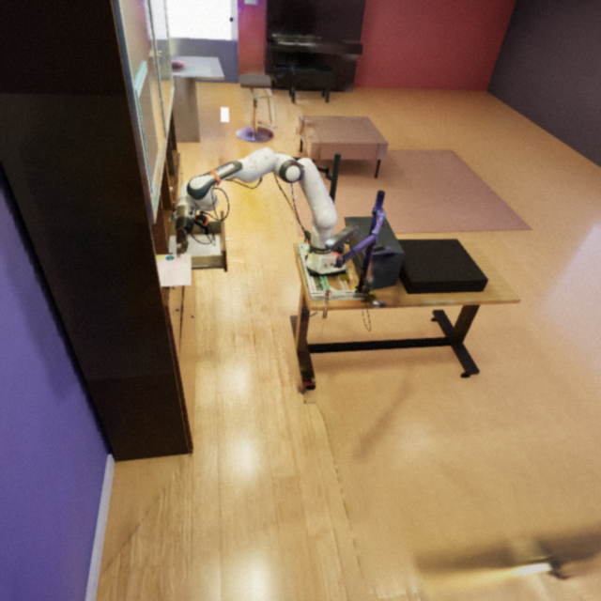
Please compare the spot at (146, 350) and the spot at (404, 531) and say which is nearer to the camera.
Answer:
spot at (146, 350)
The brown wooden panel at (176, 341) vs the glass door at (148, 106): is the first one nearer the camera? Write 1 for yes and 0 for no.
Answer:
0
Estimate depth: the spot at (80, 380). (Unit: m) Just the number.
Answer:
1.90
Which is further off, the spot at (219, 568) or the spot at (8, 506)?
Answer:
spot at (219, 568)
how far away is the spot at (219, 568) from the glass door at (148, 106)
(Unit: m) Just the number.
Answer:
1.93
